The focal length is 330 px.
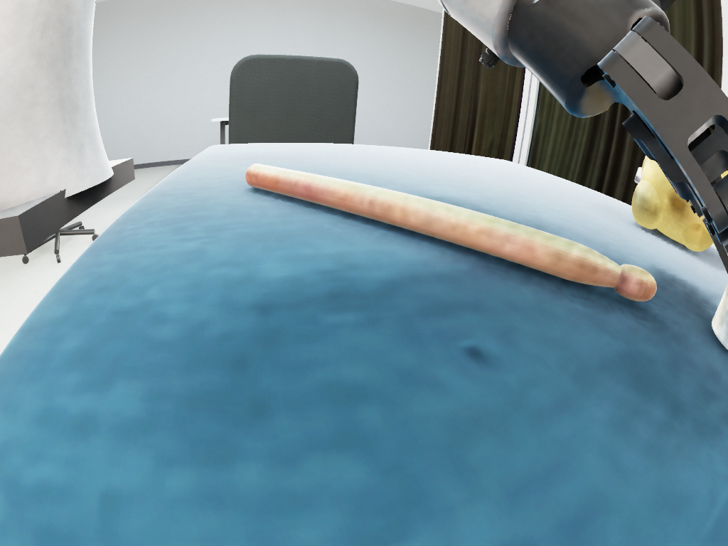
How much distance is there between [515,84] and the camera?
30.27 inches

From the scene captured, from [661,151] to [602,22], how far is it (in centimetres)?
5.3

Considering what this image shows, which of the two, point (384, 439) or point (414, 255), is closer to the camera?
point (384, 439)

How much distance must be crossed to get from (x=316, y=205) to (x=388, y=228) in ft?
0.16

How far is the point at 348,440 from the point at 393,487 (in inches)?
0.48

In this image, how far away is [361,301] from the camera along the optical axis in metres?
0.10

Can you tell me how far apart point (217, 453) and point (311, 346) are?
0.04m

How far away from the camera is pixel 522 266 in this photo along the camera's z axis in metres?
0.13

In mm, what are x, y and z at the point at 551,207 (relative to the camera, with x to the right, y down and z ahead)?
(164, -58, 257)

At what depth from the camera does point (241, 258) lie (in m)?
0.12

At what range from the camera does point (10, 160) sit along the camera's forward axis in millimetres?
103

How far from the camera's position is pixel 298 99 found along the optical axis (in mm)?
967

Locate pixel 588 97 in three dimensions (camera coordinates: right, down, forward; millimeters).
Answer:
(98, -77, 109)

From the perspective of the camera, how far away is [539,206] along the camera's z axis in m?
0.25

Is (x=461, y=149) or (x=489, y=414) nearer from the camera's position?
(x=489, y=414)

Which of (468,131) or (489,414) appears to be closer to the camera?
(489,414)

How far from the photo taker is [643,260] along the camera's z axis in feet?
0.53

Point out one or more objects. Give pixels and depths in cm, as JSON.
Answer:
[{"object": "wooden drumstick", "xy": [465, 224], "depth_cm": 13.5}]
